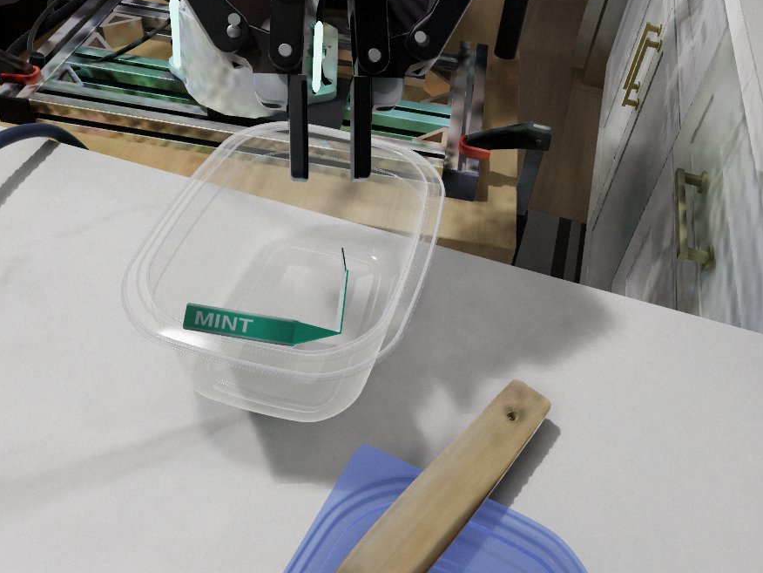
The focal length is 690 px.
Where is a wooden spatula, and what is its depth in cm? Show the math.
Pixel: (433, 510)
Edges: (423, 471), (474, 514)
Span in the image = sqrt((474 - 423)^2 + (514 - 471)^2) = 67 px
Actual span: about 2.6 cm
Distance from the camera = focal length * actual span / span in the image = 690 * 2.6 / 67 = 26.8 cm
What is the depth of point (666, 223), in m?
0.879
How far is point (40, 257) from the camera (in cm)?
36.1
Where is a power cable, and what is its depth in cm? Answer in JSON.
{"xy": [13, 133], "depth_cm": 39.5}
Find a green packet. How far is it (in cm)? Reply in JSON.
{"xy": [297, 330], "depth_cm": 24.9}
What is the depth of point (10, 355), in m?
0.316
